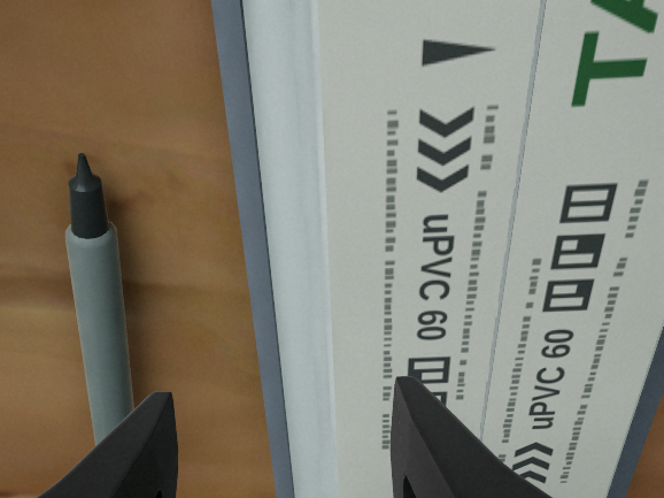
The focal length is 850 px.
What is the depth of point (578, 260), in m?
0.183
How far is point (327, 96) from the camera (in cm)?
15.6
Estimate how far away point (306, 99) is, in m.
0.184
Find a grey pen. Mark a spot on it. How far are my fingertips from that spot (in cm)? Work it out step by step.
Where the fingertips would meet: pixel (283, 416), depth ≈ 12.7 cm
Grey pen: pixel (97, 305), depth ≈ 22.5 cm
Forward = object depth - fingertip depth = 22.5 - 12.7 = 9.8 cm
Right of the fingertips ≈ -5.1 cm
Down from the fingertips ≈ -1.3 cm
Distance = √(forward² + right² + down²) = √(9.8² + (-5.1)² + (-1.3)²) = 11.1 cm
